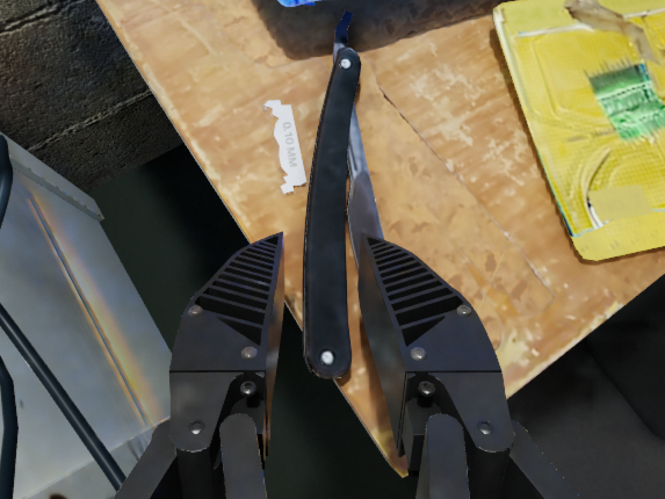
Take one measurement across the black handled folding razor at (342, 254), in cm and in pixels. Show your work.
Actual size ≈ 13.9 cm
Edge pixels: (334, 379), (356, 52)
Apparent size = √((356 − 334)² + (379 − 52)²) = 328 px
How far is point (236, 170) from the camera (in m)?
0.23
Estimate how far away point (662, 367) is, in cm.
45.1
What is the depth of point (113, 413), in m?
0.45
